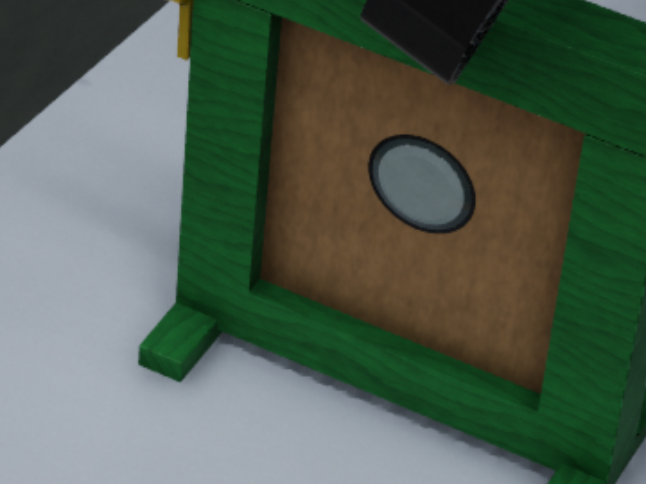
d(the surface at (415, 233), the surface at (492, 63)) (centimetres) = 7.5
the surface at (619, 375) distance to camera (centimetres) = 87.3
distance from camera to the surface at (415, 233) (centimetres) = 88.9
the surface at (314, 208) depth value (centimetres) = 90.2
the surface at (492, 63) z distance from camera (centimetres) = 83.1
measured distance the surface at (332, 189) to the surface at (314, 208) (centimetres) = 1.1
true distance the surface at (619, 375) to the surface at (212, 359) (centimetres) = 12.7
